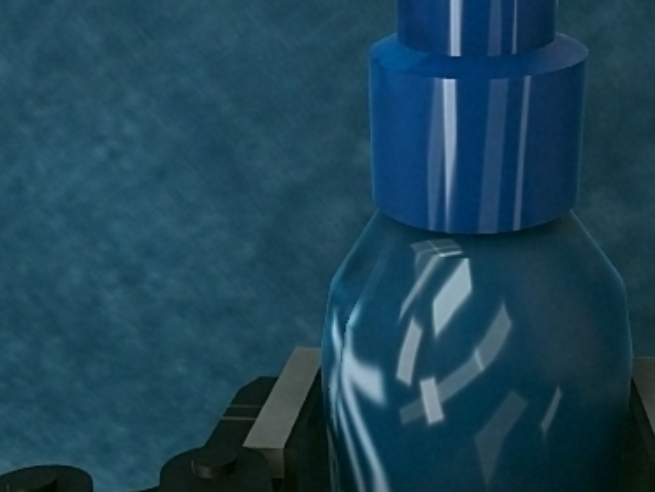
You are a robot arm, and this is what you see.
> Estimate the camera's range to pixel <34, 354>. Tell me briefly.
The camera is 9.8 in from pixel <34, 354>.
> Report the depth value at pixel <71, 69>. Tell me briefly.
8.5 in.
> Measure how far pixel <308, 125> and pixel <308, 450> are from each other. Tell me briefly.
3.9 in
